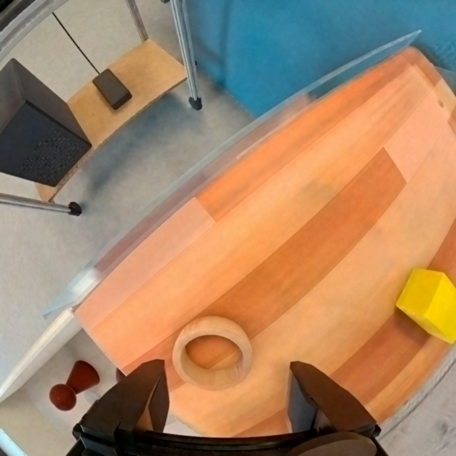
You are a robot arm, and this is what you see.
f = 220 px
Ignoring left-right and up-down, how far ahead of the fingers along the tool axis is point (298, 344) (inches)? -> 1.0 in
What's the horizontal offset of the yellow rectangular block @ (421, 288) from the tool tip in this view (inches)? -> Right by 4.7 in
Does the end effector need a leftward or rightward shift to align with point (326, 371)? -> Right
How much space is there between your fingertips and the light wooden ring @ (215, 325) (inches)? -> 1.2 in
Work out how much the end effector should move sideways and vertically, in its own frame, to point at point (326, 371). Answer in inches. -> Right by 2.5 in, down by 0.7 in
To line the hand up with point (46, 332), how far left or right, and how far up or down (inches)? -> Left by 5.1 in, up by 0.0 in
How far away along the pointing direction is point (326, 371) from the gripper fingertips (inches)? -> 1.1 in
